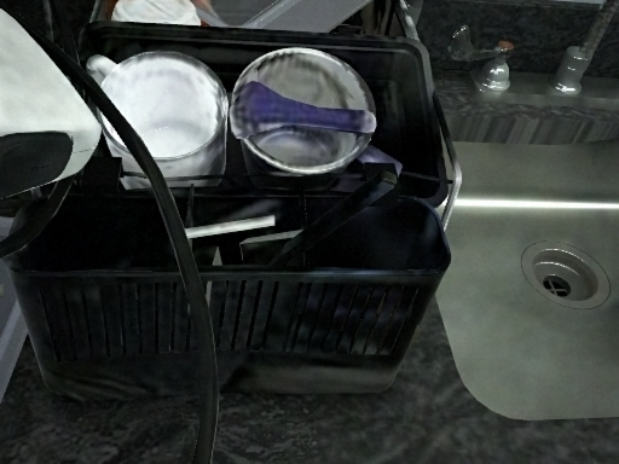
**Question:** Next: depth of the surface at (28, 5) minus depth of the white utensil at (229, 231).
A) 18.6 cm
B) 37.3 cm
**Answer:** B

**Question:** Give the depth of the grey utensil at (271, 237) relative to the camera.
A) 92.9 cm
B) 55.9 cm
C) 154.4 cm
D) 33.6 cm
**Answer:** D

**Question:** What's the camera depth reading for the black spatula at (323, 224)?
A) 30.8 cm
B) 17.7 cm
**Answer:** A

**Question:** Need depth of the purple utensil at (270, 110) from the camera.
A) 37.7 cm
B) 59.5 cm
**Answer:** A

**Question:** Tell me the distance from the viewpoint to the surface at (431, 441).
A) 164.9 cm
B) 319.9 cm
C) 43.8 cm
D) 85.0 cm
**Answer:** C

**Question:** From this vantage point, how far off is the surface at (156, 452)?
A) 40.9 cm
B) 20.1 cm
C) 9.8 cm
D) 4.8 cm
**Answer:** A

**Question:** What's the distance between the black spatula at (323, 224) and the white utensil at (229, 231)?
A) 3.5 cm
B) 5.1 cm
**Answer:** B

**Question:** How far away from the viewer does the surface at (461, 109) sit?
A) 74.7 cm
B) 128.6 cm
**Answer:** A

